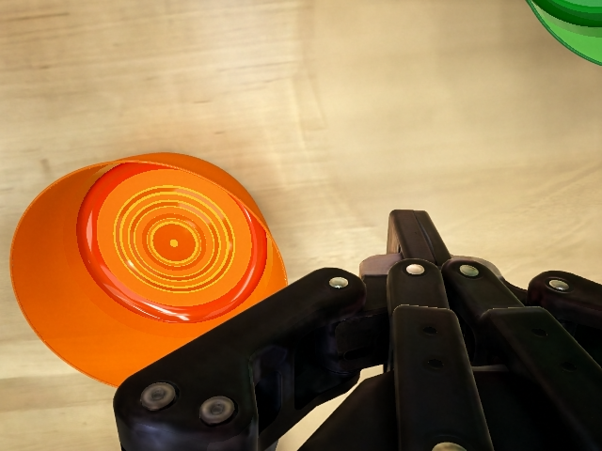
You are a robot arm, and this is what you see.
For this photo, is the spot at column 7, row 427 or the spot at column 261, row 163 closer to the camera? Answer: the spot at column 261, row 163
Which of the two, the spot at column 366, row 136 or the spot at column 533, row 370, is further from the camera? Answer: the spot at column 366, row 136
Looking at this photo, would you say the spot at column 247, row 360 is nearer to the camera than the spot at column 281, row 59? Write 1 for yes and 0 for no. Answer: 1
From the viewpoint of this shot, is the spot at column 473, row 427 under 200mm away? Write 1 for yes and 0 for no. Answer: 1
